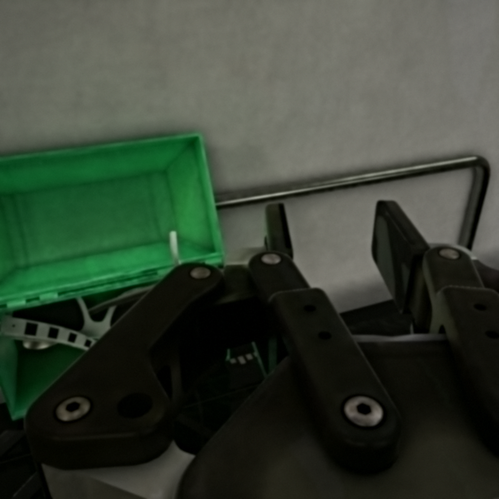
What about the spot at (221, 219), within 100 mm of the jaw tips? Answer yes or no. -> no
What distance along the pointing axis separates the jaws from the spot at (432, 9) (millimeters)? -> 221 mm
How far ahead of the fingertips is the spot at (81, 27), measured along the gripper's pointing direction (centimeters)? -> 14.0 cm
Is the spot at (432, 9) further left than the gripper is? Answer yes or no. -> no
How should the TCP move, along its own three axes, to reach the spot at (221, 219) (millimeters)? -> left 43 mm / down 75 mm / forward 170 mm
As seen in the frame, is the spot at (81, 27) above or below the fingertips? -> above
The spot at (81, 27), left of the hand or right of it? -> left
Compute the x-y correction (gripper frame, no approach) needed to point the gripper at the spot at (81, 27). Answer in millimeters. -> left 115 mm / up 54 mm
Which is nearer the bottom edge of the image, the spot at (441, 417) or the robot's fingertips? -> the spot at (441, 417)
